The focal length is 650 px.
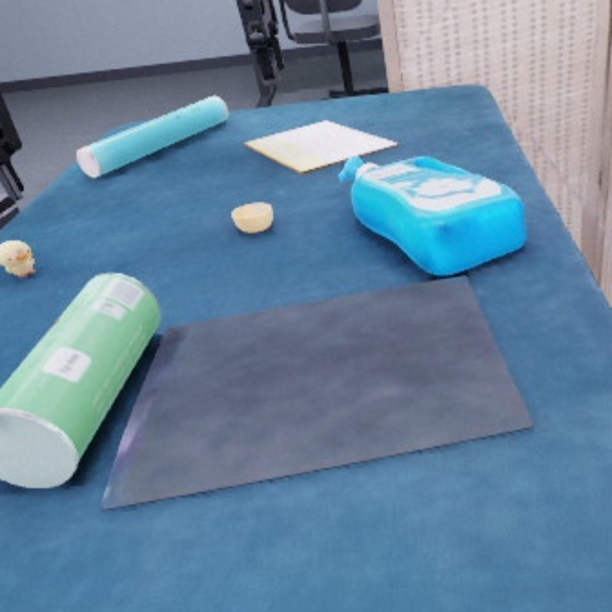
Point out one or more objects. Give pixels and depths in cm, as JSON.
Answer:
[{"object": "light blue tube", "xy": [206, 115], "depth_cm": 129.0}, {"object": "green chips can", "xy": [113, 341], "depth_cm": 56.0}, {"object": "dark grey sheet", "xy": [195, 387], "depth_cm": 56.5}, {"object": "blue pump bottle", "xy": [445, 219], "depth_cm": 62.8}]

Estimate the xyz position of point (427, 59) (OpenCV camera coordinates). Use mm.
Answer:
(251, -457, 1350)

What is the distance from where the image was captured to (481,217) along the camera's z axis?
0.635 meters

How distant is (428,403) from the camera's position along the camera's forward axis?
477 mm

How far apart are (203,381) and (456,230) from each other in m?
0.270

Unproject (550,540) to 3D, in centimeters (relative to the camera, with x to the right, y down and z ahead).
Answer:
(14.2, 13.5, 34.1)

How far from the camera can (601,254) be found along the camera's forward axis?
4.446 feet

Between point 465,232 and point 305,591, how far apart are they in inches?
15.44

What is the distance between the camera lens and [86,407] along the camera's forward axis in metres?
0.500

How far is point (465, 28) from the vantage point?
1.297m

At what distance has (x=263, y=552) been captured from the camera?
388mm

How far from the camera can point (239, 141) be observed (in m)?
1.213

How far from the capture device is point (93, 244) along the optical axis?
90.0 centimetres

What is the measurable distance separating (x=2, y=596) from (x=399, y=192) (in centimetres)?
49.6
